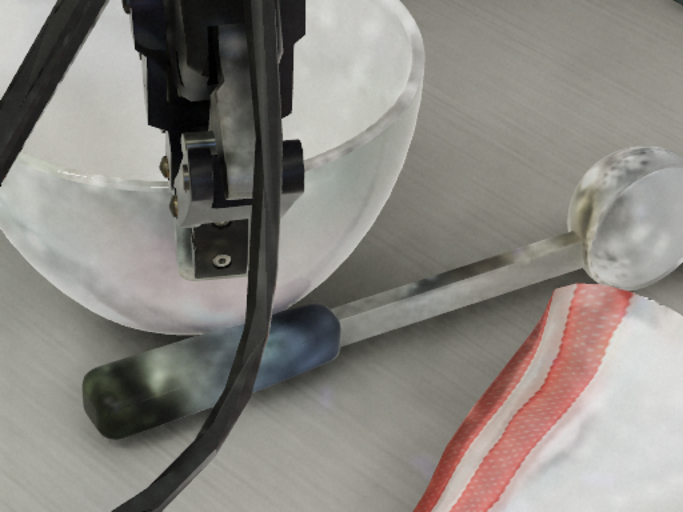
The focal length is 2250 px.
Of the two, the point at x=452, y=20 and the point at x=447, y=336, which one is farther back?
=> I think the point at x=452, y=20.
Of the two, the utensil at x=646, y=188 and the point at x=130, y=231, which one is farther back?
=> I think the utensil at x=646, y=188.
Depth reading at the point at x=612, y=224? In mm, please.
=> It's roughly 667 mm from the lens.
From the camera, how far is the point at x=367, y=228? In mm, please.
=> It's 613 mm away.
From the camera's point of view, is the point at x=382, y=354 more than 400 mm away?
=> Yes
Could you estimate how far the point at x=202, y=359 is from the camera? In mm, please.
=> That's 606 mm.
